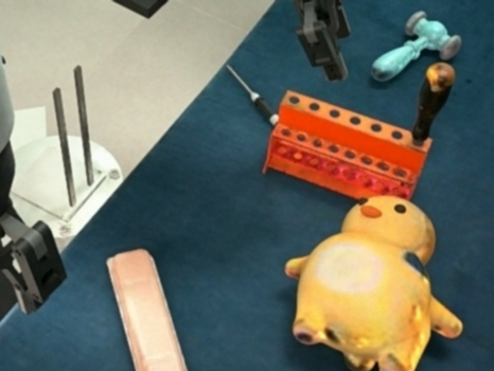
What's the minimum gripper opening that fits around the black screwdriver seen at column 442, row 85? In mm, please. Return JSON.
=> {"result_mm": 27}
Give me the range from the camera to the orange rack seen at column 320, row 169. In mm, please. Return JSON.
=> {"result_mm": 1065}
